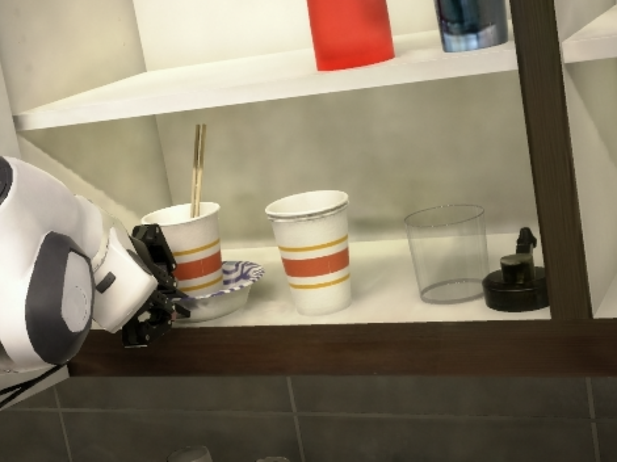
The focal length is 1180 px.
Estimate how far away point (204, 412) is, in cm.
170.5
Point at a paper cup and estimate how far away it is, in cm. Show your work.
Location: (323, 269)
Edges: (283, 266), (349, 256)
Apparent span = √((349 - 283)² + (266 - 256)²) = 67 px
Real span ≈ 6.9 cm
Distance from the camera = focal length × real span / apparent span = 1180 × 6.9 / 67 = 121.5 cm
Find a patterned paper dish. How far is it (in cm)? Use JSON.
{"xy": [235, 272], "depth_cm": 136.5}
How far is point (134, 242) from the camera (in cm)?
114.6
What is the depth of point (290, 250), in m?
1.218
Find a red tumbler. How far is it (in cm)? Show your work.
Location: (355, 12)
Edges: (308, 17), (387, 4)
Apparent span = √((387 - 308)² + (17 - 4)²) = 80 px
Real span ≈ 7.7 cm
Distance from the camera = focal length × real span / apparent span = 1180 × 7.7 / 80 = 113.6 cm
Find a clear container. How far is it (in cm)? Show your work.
Location: (458, 255)
Edges: (412, 258), (486, 251)
Apparent span = √((486 - 412)² + (258 - 251)²) = 74 px
Real span ≈ 7.4 cm
Distance from the camera = focal length × real span / apparent span = 1180 × 7.4 / 74 = 118.0 cm
